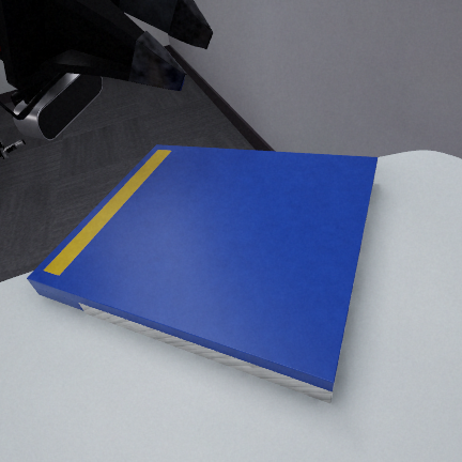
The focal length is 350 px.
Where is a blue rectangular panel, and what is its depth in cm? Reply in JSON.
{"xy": [213, 232], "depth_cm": 14.8}
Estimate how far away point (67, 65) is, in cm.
17.1
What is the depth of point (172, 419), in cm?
10.9
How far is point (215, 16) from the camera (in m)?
1.545
